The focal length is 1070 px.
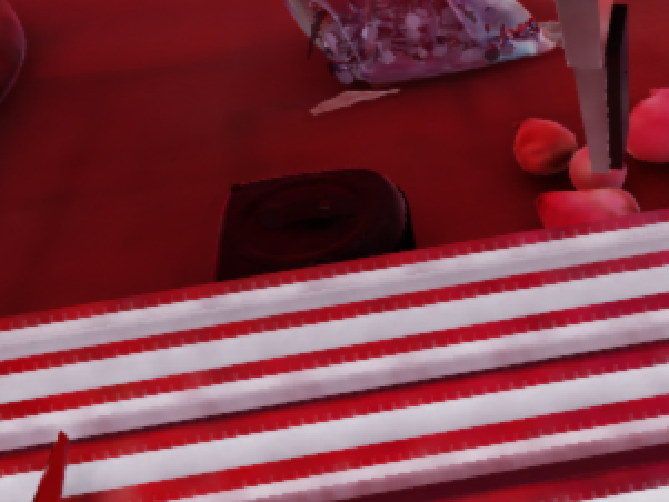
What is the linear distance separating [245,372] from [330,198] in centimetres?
9.2

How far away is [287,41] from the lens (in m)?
0.538

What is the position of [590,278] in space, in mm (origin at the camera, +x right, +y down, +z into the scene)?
(61, 7, 255)

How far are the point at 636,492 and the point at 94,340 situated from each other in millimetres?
153

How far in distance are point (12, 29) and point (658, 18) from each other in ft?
1.087

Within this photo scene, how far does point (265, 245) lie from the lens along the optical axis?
1.056ft

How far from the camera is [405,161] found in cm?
41.4

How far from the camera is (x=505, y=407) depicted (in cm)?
23.2

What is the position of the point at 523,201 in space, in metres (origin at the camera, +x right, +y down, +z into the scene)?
(0.066, -0.017, 0.374)

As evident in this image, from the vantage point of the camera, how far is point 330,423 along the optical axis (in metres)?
0.233

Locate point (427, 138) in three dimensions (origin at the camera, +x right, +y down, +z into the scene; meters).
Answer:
(0.037, -0.045, 0.425)

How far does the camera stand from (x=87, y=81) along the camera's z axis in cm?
53.8

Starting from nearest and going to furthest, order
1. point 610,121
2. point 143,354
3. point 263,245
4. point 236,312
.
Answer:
point 610,121 < point 143,354 < point 236,312 < point 263,245

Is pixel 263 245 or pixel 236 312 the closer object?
pixel 236 312

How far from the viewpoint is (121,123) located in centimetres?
48.9

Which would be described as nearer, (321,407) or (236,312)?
(321,407)

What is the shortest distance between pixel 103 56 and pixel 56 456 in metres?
0.371

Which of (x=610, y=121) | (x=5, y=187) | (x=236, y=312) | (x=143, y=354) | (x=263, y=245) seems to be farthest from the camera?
(x=5, y=187)

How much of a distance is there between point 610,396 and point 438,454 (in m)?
0.042

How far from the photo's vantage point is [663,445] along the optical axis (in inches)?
8.85

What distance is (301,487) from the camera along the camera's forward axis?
0.223 meters

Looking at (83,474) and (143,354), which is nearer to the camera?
(83,474)

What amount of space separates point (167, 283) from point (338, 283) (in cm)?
11.2
